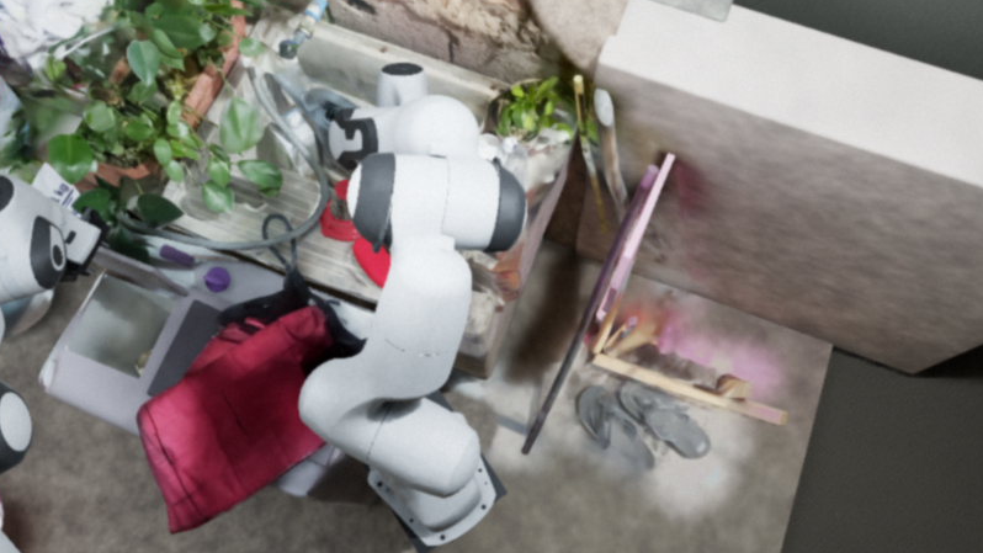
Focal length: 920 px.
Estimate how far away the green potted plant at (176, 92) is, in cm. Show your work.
True size ≈ 39.8 cm
Opposite edges: (57, 172), (256, 39)
Size in pixels = √((256 - 57)² + (172 - 39)²) = 239 px
Depth = focal length × true size / size in pixels = 920 × 39.8 / 239 = 153.2 cm
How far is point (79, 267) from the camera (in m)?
1.48
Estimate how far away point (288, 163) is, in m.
2.07
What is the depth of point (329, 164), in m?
2.04
